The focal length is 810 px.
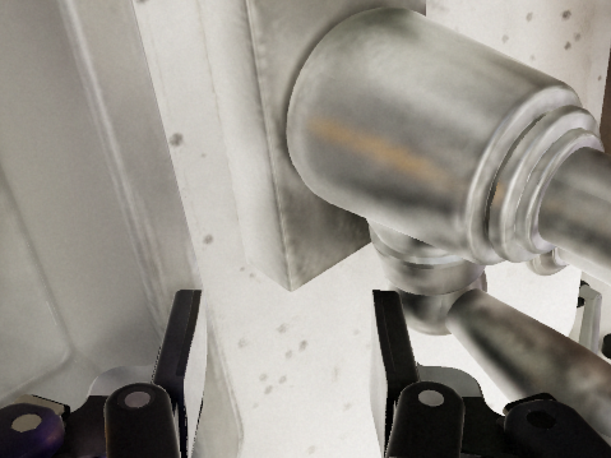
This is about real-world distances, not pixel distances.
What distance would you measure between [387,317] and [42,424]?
7.4 centimetres

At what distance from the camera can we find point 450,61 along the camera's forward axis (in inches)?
6.11

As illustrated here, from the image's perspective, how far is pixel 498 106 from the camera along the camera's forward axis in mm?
145

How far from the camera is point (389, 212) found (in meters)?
0.162

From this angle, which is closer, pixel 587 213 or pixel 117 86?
pixel 587 213

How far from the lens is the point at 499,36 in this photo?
9.55 inches

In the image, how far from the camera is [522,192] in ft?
0.472

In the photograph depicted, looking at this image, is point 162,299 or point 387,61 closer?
point 387,61

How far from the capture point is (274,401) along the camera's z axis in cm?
25.0

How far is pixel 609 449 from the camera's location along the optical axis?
0.441 feet

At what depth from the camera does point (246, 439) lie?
9.79 inches

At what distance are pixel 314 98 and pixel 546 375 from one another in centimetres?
7.5

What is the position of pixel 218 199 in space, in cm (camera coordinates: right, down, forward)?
(-2.1, -0.7, 19.9)

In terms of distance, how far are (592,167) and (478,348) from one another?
5.7 cm

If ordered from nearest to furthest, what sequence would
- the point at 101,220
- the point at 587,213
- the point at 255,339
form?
1. the point at 587,213
2. the point at 101,220
3. the point at 255,339

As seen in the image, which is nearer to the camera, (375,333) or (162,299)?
(375,333)

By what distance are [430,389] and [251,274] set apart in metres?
0.081

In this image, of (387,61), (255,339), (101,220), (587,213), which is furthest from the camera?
(255,339)

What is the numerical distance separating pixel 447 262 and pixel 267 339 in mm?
75

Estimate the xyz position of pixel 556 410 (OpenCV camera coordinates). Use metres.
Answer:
(0.045, 0.032, 0.143)

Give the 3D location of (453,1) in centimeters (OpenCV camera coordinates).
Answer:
(4.1, -6.3, 22.3)

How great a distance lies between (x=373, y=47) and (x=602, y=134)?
17.5cm

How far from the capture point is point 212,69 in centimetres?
18.0
